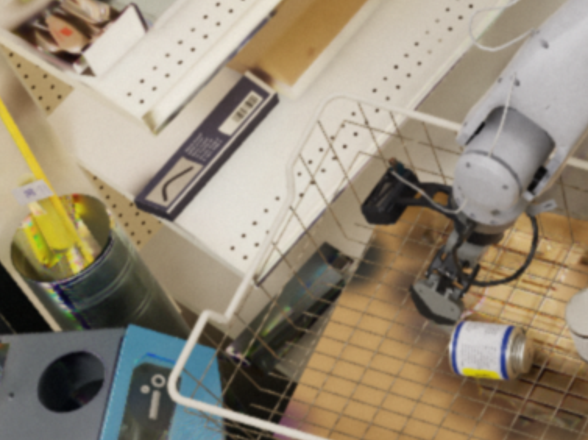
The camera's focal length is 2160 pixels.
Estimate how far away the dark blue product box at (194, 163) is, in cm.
335.9
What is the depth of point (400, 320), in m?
2.731
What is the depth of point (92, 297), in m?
3.190
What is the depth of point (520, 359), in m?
2.603
